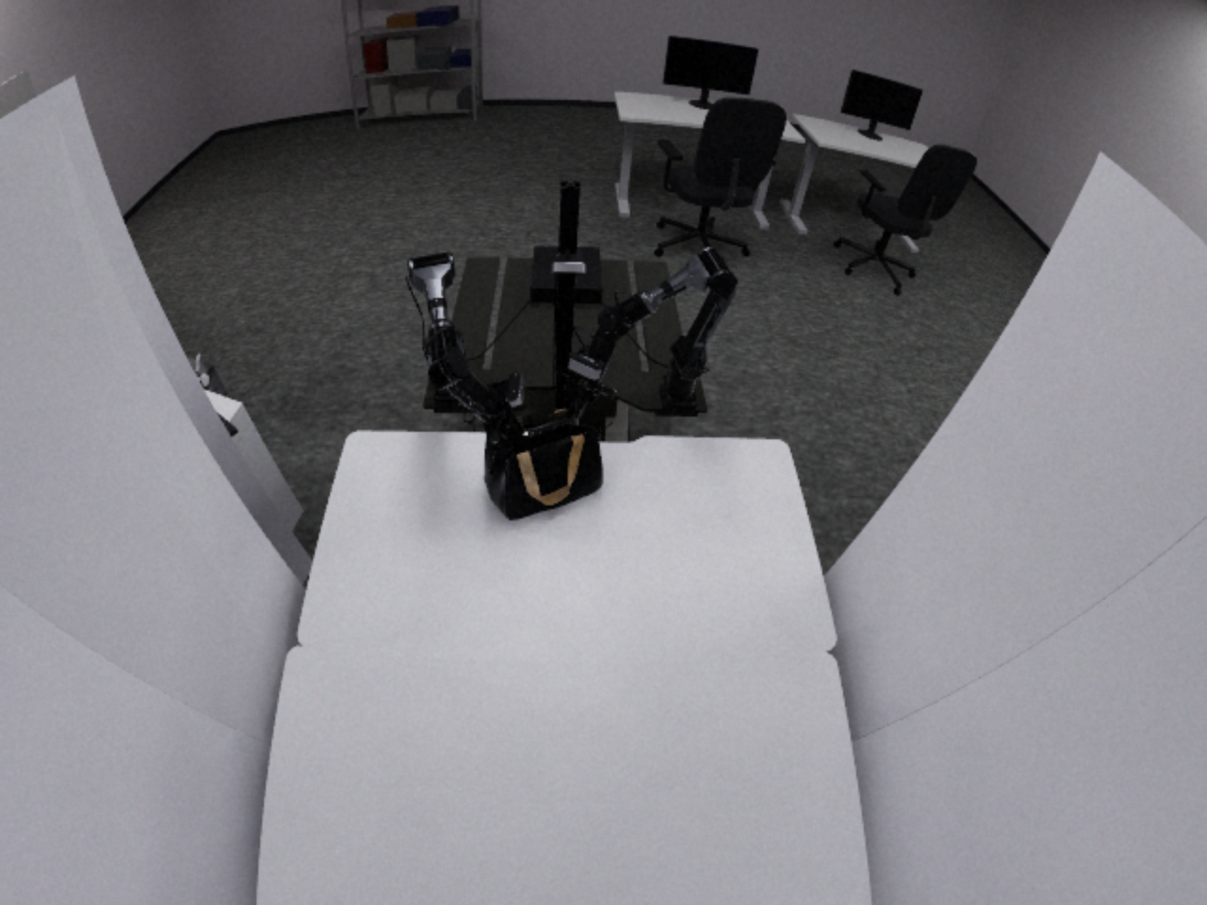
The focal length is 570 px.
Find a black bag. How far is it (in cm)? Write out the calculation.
Position in the image: (564, 466)
Endpoints: (488, 491), (599, 438)
Apparent span = sqrt((599 - 488)^2 + (491 - 438)^2) = 123 px
True span: about 28.9 cm
Distance from the camera = focal length * true span / apparent span = 570 * 28.9 / 123 = 133.9 cm
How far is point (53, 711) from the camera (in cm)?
41.1
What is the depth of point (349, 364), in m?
2.619
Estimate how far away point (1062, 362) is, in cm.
58.8
